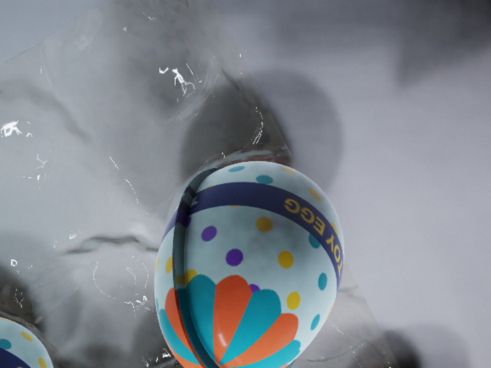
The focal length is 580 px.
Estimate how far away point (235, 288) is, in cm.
12.5
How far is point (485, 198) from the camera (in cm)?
19.4
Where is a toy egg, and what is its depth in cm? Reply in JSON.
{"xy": [220, 299], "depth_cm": 12.4}
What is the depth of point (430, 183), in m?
0.190
